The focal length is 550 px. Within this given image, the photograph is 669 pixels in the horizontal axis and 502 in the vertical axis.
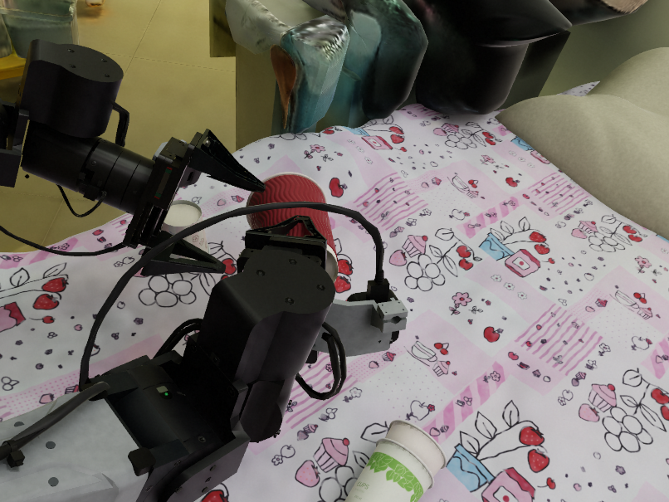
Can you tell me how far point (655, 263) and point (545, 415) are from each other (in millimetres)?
418

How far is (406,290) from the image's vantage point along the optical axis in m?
0.820

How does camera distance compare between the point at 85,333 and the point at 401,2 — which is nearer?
the point at 85,333

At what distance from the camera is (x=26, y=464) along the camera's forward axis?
0.806ft

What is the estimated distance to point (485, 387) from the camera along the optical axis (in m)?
0.719

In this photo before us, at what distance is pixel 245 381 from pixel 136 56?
1.998 m

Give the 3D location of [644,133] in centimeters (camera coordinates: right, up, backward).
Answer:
(60.0, 22.8, -103.7)

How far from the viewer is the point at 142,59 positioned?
202.4 centimetres

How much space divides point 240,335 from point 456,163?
808 mm

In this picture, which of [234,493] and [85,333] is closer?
[234,493]

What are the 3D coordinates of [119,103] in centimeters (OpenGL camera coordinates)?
(-69.7, 48.2, -180.6)

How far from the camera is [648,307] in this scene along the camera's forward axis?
841mm

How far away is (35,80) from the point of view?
1.478ft

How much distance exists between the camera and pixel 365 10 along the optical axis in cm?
95.9

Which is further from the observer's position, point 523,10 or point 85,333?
point 523,10

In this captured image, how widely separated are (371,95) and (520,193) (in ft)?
1.101

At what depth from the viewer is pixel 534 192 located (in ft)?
3.383
